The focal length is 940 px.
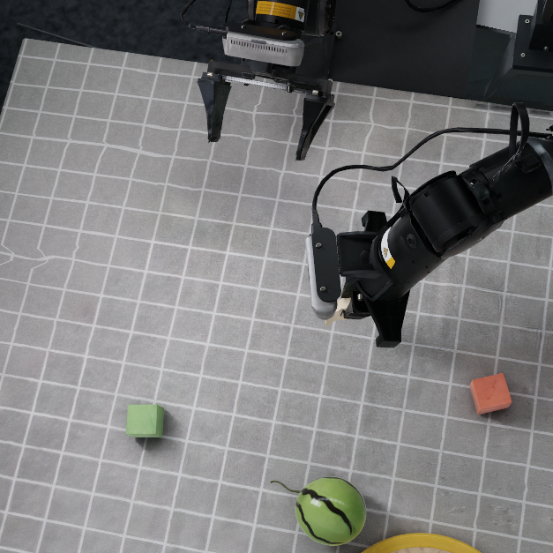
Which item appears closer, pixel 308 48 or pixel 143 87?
pixel 308 48

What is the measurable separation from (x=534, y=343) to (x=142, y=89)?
1.934 feet

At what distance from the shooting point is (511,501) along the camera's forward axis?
1022mm

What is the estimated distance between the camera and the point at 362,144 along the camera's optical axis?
1.168 m

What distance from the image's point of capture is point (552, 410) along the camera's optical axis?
3.433 ft

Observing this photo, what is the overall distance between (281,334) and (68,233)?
301 millimetres

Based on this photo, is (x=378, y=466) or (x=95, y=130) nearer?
(x=378, y=466)

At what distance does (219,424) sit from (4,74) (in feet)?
4.406

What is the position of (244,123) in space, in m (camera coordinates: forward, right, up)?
(1.193, -0.040, 0.195)

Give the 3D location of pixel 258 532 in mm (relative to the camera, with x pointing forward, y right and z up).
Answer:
(1040, -20, -284)

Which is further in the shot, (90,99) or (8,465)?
(90,99)

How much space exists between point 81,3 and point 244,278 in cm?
128.3

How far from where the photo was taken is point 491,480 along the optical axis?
3.382ft

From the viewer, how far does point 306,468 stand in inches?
41.55

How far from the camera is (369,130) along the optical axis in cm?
117.2

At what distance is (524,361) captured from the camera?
1066 mm

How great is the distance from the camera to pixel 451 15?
3.981 ft
